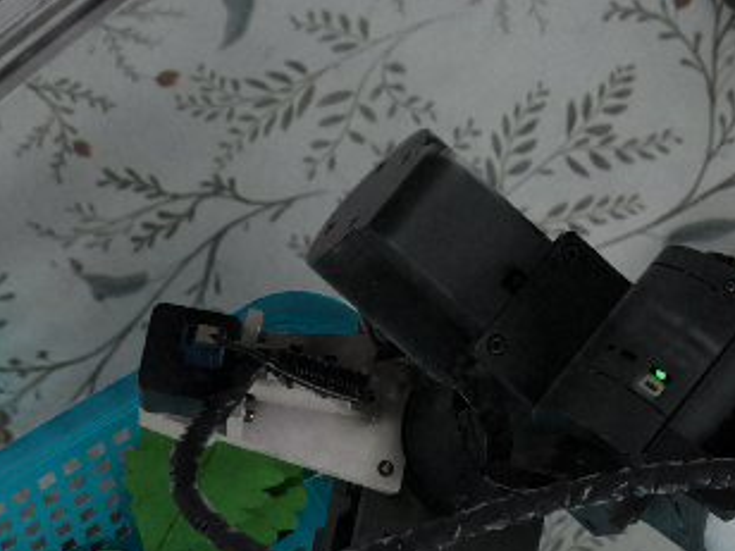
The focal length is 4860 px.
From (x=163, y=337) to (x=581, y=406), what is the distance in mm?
189

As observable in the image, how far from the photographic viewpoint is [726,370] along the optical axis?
1453 millimetres

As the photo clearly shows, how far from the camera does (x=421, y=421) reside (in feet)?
5.216

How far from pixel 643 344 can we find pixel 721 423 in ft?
0.109

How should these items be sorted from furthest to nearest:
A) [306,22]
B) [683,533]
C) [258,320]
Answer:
[306,22] → [258,320] → [683,533]

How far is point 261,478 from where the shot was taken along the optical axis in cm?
179.1

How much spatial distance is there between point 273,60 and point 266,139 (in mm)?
33

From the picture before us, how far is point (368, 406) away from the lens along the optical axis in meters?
1.601

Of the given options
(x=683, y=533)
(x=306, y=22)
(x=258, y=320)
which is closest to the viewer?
(x=683, y=533)

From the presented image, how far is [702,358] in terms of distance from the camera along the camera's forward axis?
1452mm

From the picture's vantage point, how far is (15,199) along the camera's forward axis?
1887mm

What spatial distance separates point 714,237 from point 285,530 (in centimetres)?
20.4

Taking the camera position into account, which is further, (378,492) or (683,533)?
(378,492)

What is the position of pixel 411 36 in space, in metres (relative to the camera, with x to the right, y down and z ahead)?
(0.017, -0.094, 1.911)

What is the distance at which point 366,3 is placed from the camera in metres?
1.915

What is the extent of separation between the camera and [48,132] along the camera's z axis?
1895mm

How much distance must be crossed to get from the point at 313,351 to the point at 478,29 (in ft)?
1.090

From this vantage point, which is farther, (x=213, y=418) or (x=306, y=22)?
(x=306, y=22)

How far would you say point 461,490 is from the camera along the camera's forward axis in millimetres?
1583

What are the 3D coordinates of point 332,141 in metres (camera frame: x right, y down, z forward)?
(-0.013, -0.052, 1.897)

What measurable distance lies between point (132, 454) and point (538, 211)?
21.0cm

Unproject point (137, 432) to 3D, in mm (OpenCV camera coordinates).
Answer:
(-84, 57, 1771)
